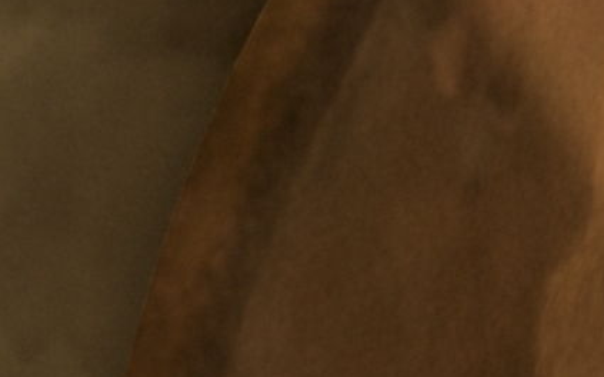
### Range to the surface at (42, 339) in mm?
141

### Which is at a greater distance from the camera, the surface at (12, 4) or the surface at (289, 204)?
surface at (12, 4)

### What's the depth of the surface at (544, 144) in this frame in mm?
132

